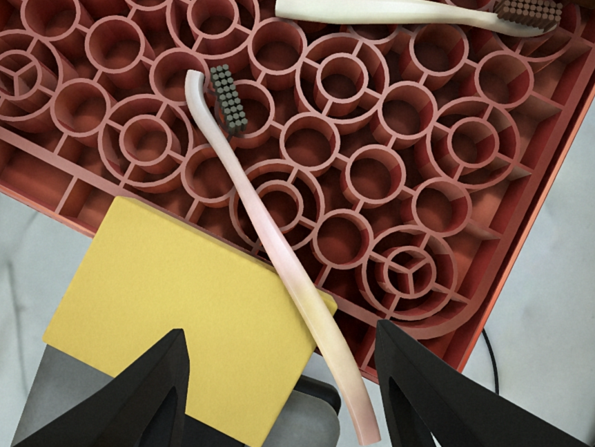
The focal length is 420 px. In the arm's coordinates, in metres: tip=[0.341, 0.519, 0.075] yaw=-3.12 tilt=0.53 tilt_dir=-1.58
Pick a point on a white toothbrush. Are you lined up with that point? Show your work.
White toothbrush: pixel (514, 14)
Going straight down, the gripper lands at: (279, 307)
Error right in the image ~ 0.116 m
Error up in the image ~ 0.131 m
Image right, in the arm's axes = (cos(yaw), sin(yaw)) = (cos(-3.12), sin(-3.12)) = (-1.000, -0.022)
Image up, in the arm's axes = (-sin(yaw), cos(yaw)) = (0.022, -1.000)
Move = error right * image right + error up * image up = 0.116 * (-1.000, -0.022) + 0.131 * (0.022, -1.000) = (-0.113, -0.134) m
Target = tip + move = (0.341, 0.519) + (-0.113, -0.134) = (0.228, 0.385) m
Distance to move = sqrt((-0.113)**2 + (-0.134)**2) = 0.175 m
Lined up (within 0.02 m)? 0.175 >= 0.02, so no
